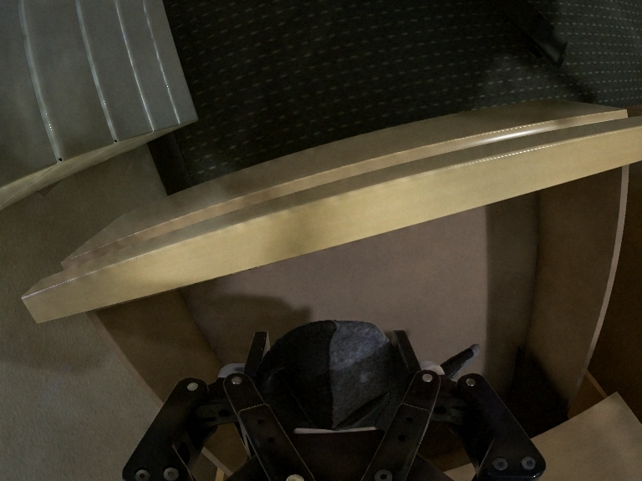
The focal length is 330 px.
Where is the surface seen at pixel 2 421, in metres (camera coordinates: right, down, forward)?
(-0.247, 0.140, 0.135)

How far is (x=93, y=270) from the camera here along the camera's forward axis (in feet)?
0.394

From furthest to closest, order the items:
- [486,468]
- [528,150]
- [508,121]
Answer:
[508,121], [528,150], [486,468]

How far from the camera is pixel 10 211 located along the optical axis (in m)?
0.201

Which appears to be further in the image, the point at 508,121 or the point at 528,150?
the point at 508,121

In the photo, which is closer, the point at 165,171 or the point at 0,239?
the point at 0,239

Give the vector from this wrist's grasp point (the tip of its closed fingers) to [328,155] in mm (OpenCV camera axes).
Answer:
(-1, -104, 7)

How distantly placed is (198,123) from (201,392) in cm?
57.3

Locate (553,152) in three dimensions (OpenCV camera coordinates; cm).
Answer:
(9.3, -3.5, 10.4)

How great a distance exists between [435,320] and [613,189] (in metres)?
0.189

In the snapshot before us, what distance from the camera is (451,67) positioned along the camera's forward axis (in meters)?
0.540

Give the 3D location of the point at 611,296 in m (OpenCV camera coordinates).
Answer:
(0.339, 0.065, 0.269)

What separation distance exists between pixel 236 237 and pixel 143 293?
2.05 inches

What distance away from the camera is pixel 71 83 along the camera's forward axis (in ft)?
0.555

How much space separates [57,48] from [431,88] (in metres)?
0.596

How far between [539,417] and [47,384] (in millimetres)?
492

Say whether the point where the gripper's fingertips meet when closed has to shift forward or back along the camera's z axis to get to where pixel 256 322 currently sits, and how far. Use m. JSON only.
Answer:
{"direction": "forward", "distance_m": 0.092}

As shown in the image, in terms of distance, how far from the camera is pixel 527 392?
0.958ft

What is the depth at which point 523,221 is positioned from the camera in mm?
242

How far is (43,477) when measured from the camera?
0.146 m

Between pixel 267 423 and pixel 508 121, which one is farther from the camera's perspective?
pixel 508 121

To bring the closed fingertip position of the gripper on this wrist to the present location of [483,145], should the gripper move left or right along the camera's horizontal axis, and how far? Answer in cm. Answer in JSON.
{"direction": "right", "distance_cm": 6.3}

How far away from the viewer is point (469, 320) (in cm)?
28.2

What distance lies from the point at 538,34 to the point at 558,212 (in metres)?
0.509

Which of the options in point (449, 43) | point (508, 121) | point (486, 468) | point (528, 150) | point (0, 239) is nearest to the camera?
point (486, 468)

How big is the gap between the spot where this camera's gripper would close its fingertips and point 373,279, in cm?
9.0

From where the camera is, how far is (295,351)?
13.5 centimetres
